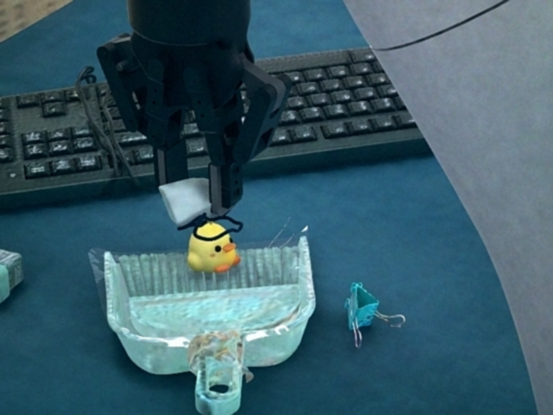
How far off is the teal binder clip at (x=365, y=314) from the light green dustpan at (x=243, y=314) (inches)?
Answer:
about 3.2 inches
In this picture, how far from the camera is the spot at pixel (x=468, y=266) (inches)?
Answer:
about 49.2 inches
What is the distance between the camera and the light green dustpan at (x=243, y=314) (inches)?
Answer:
about 46.0 inches
Tell me how far into the scene the spot at pixel (x=183, y=181) sits, measured from the camera. Give it in inches.
Answer:
about 44.3 inches
Does the teal binder clip at (x=365, y=314) sit beyond the 36 inches mark from the camera?
Answer:
yes
Checking: how far is the spot at pixel (x=467, y=307) from my camera right now (inches)?
Answer:
about 47.7 inches
What depth does the camera see the spot at pixel (x=40, y=190) at (inches)?
Answer:
about 51.7 inches
What distance separates the spot at pixel (x=303, y=380) from the camera (inches)?
Answer:
about 45.5 inches
